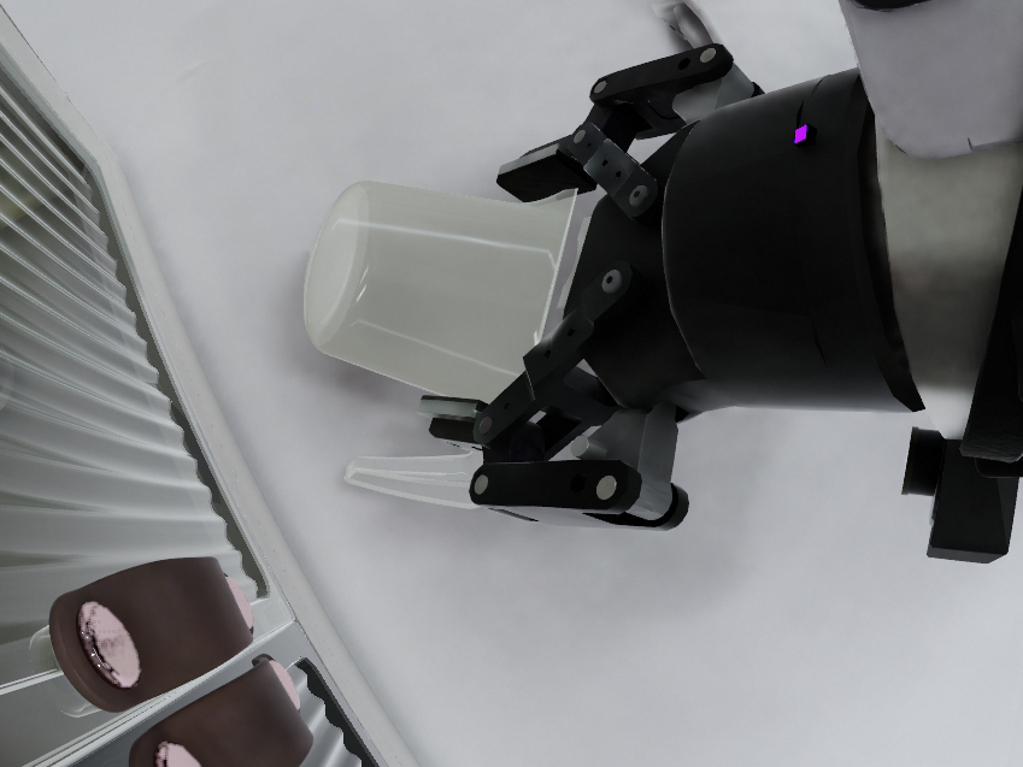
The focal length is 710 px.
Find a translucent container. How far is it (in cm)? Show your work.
Position in the image: (445, 294)
Endpoints: (313, 245), (550, 301)
Size in the image = √((550 - 313)² + (301 - 245)²) = 244 px
True size ≈ 8.2 cm
Depth = focal length × true size / size in the image = 710 × 8.2 / 244 = 23.9 cm
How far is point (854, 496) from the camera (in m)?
0.29
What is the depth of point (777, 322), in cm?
12.6
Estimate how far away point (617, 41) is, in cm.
35.5
